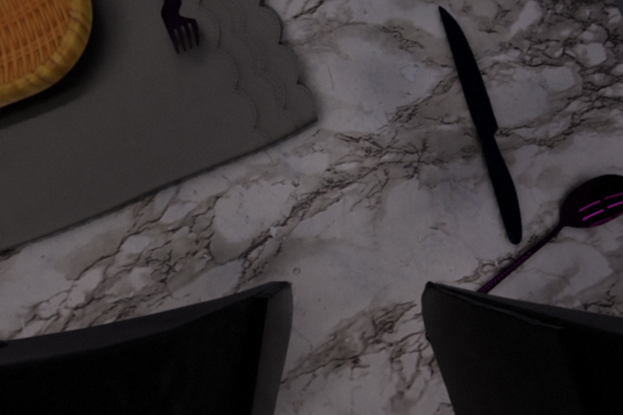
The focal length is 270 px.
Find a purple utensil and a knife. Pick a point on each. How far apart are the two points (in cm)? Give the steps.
Purple utensil: at (595, 206), depth ≈ 23.1 cm
Knife: at (506, 197), depth ≈ 22.8 cm
Gap across the image ≈ 8.1 cm
Depth gap = 23.1 - 22.8 = 0.3 cm
Distance = sqrt(gap across the image^2 + depth gap^2) = sqrt(8.1^2 + 0.3^2) = 8.1 cm
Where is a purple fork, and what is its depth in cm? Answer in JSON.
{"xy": [174, 7], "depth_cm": 21.3}
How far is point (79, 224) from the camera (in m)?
0.204
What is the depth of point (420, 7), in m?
0.236
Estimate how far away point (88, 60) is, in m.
0.207
